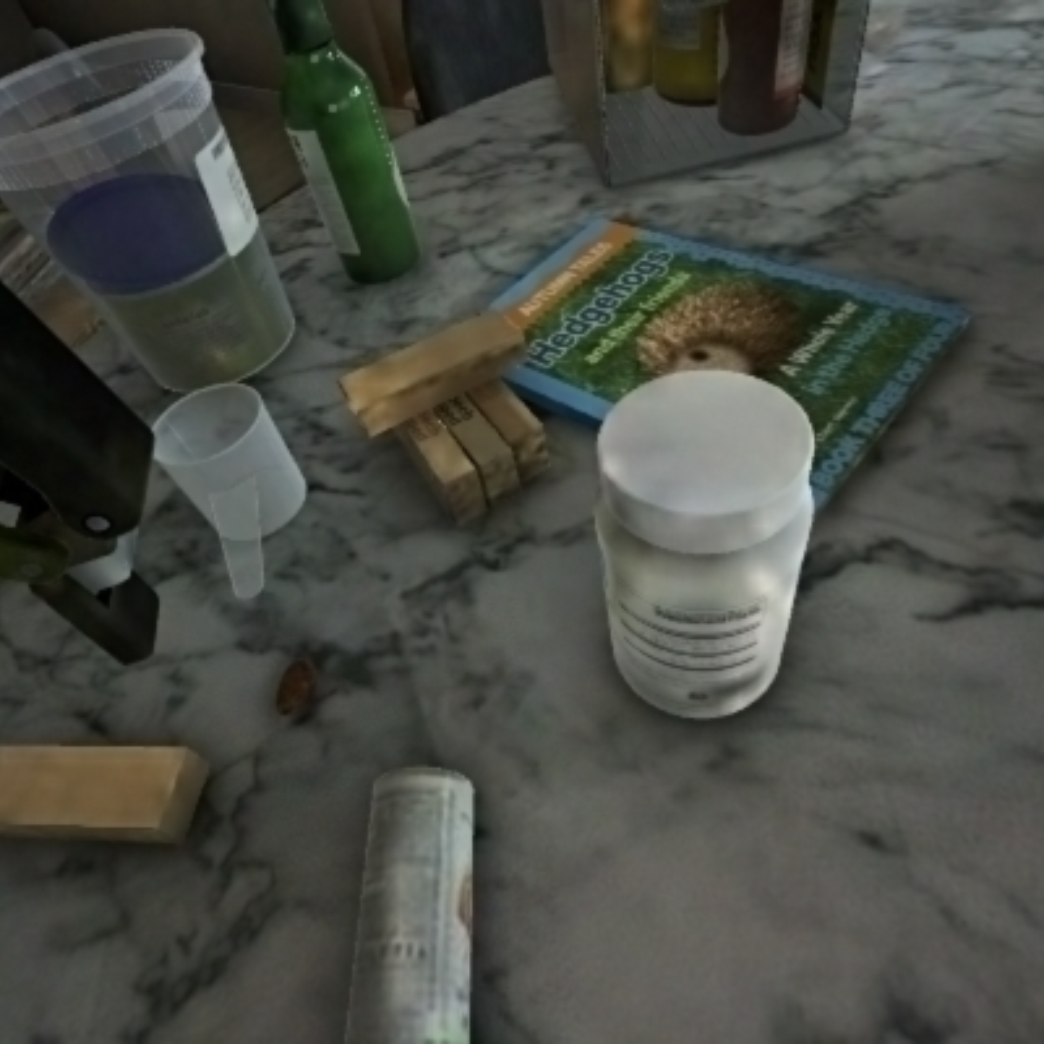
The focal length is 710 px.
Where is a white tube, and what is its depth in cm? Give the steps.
Position in the image: (437, 846)
Edges: (360, 904), (472, 907)
Span in the image = √((472 − 360)² + (907 − 904)²) = 112 px
Actual span ≈ 2.8 cm
Depth = focal length × actual span / span in the image = 710 × 2.8 / 112 = 17.7 cm
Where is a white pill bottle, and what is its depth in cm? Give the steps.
Position in the image: (716, 604)
Edges: (606, 598), (793, 600)
Span in the image = √((793 − 606)² + (600 − 598)²) = 187 px
Actual span ≈ 4.7 cm
Depth = focal length × actual span / span in the image = 710 × 4.7 / 187 = 17.8 cm
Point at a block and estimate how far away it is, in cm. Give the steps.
Position in the image: (476, 343)
Edges: (351, 409), (521, 331)
Span in the image = √((521 − 351)² + (409 − 331)²) = 187 px
Actual span ≈ 7.6 cm
Depth = focal length × actual span / span in the image = 710 × 7.6 / 187 = 28.9 cm
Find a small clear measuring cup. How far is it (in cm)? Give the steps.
Position in the image: (220, 478)
Edges: (198, 508), (289, 454)
Span in the image = √((289 − 198)² + (508 − 454)²) = 106 px
Actual span ≈ 4.2 cm
Depth = focal length × actual span / span in the image = 710 × 4.2 / 106 = 28.1 cm
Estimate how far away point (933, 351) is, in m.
0.283
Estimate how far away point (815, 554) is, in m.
0.244
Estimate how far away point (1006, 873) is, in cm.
17.6
